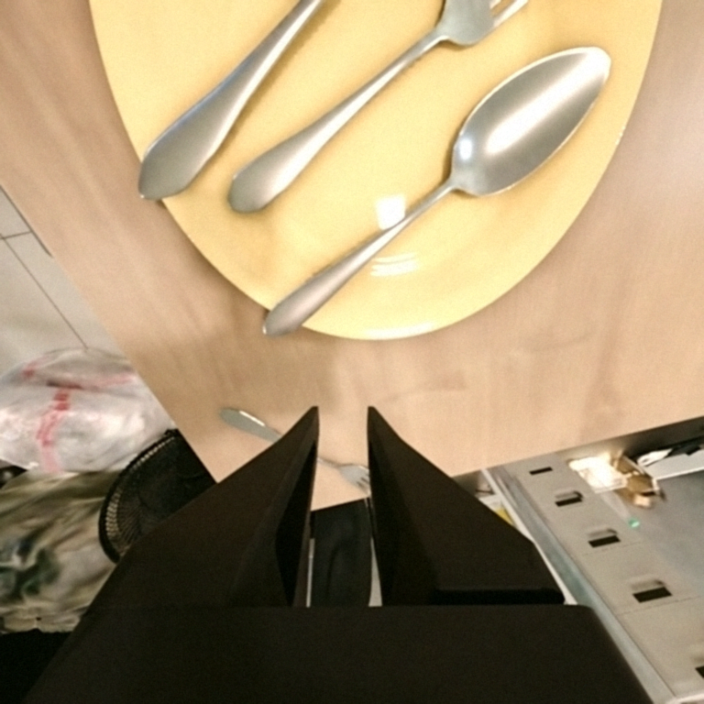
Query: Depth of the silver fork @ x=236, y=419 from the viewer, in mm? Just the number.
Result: 195
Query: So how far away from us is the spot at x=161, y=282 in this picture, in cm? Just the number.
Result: 14.9
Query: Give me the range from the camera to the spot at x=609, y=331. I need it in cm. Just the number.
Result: 19.7
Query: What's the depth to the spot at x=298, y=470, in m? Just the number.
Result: 0.073
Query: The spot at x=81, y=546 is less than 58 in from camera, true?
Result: yes
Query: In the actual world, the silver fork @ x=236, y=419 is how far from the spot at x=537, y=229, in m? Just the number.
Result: 0.235
